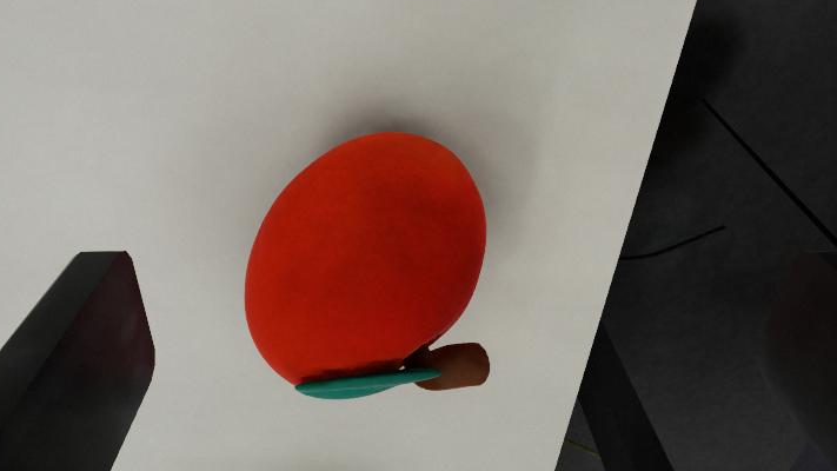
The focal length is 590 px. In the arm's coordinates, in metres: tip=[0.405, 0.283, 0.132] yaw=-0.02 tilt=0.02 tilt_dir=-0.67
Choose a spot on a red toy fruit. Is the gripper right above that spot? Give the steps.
Red toy fruit: at (326, 306)
Where the gripper would land: (414, 56)
Gap right in the picture ≈ -0.024 m
Gap up in the picture ≈ -0.042 m
Picture right, in the arm's axes = (cos(yaw), sin(yaw)) = (cos(-0.02), sin(-0.02)) = (1.000, -0.020)
Picture up, in the arm's axes = (-sin(yaw), cos(yaw)) = (0.020, 1.000)
Move = gap right × picture right + gap up × picture up = -0.024 × (1.000, -0.020) + (-0.042) × (0.020, 1.000) = (-0.025, -0.042) m
Target = tip + move = (0.405, 0.283) + (-0.025, -0.042) = (0.380, 0.241) m
Length of the move = √((-0.025)² + (-0.042)²) = 0.049 m
Lined up (within 0.02 m)? 0.049 ≥ 0.02, so no
